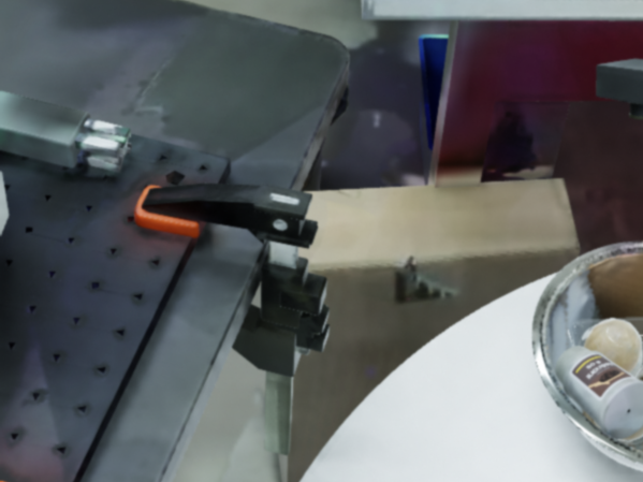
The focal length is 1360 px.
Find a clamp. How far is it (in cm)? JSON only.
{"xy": [298, 312], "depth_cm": 83.1}
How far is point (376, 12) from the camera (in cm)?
131.3
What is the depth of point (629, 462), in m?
0.933
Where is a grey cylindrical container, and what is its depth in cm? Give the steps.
Location: (633, 396)
Endpoints: (587, 413), (618, 366)
Size in the image = √((618 - 587)² + (413 - 366)²) = 56 px
Physical size ≈ 3.9 cm
Depth = focal length · physical size / size in the image = 1360 · 3.9 / 56 = 94.7 cm
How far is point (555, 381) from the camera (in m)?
0.929
